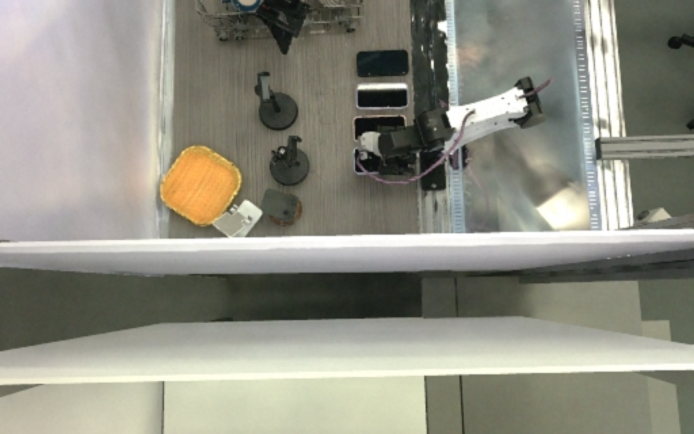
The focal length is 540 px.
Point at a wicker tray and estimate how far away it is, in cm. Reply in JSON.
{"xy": [202, 187], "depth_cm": 153.6}
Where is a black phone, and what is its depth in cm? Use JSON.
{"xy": [393, 61], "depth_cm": 156.3}
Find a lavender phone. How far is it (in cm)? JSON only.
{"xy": [374, 99], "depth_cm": 154.9}
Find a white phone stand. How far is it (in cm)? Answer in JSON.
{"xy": [239, 217], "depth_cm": 145.6}
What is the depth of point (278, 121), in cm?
154.1
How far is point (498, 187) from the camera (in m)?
1.521
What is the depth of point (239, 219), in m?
1.452
